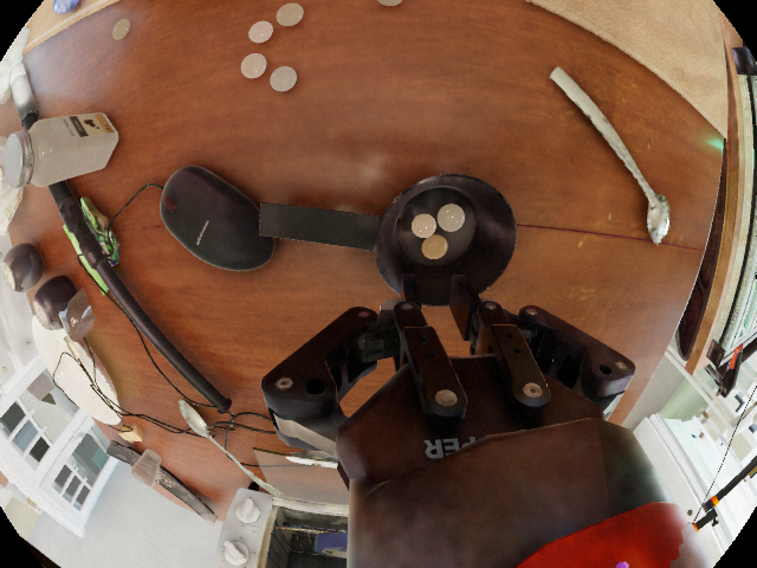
How far are the tips of the gripper jaws from the spot at [299, 153]? Reply in plain English.
Answer: The gap between the jaw tips and the spot at [299, 153] is about 0.132 m.
From the wrist cam's point of view, where is the silver spoon at [659, 225] relative to the gripper's aim, horizontally and vertically? Reply in plain English.
Answer: To face the silver spoon at [659, 225] head-on, the hand should translate 0.232 m right and 0.045 m up.
How far is the jar at [70, 155] from where the fingertips are? Reply in plain English.
Answer: The distance separating the jar at [70, 155] from the fingertips is 0.294 m.
Determine the left-right offset of the black computer mouse at [215, 221] from the fingertips. Reply in plain English.
Answer: Centering the tool tip on the black computer mouse at [215, 221] calls for a sideways translation of 0.143 m left.
